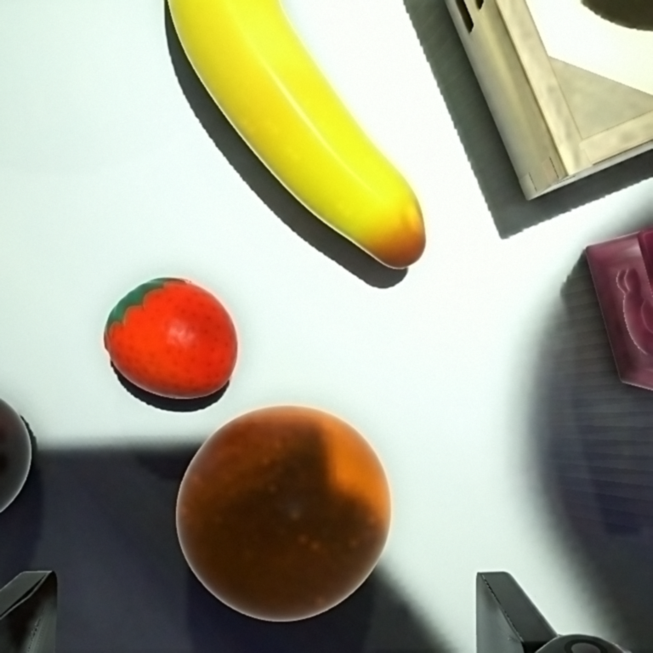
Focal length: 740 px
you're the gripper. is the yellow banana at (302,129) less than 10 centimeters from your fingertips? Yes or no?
No
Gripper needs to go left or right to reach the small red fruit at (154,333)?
left
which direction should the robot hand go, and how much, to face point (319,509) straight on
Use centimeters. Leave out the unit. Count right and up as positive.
1.0, 0.6
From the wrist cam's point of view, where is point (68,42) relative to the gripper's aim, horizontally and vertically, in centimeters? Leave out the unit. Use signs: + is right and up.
-8.6, 16.7
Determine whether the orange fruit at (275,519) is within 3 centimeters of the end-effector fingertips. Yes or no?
No
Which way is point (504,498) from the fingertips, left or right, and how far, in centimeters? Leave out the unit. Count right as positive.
8.0
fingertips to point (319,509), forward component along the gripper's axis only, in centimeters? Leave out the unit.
5.2
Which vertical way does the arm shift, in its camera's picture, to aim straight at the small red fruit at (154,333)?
up
